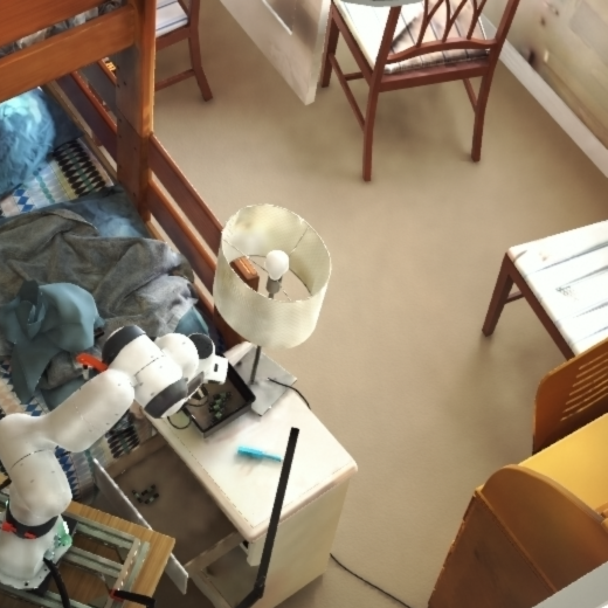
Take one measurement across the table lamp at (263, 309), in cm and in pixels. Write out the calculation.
Real size ≈ 26.1 cm
Edges: (212, 295), (315, 324)
Apparent size = √((315 − 212)² + (324 − 295)²) = 107 px
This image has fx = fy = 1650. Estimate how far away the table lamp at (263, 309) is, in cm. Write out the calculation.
Depth = focal length × real size ÷ apparent size = 1650 × 26.1 ÷ 107 = 402.5 cm
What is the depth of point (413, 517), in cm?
495.8
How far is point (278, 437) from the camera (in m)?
4.281
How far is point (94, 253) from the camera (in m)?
4.448
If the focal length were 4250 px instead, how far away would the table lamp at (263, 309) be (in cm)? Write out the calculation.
Depth = focal length × real size ÷ apparent size = 4250 × 26.1 ÷ 107 = 1036.7 cm
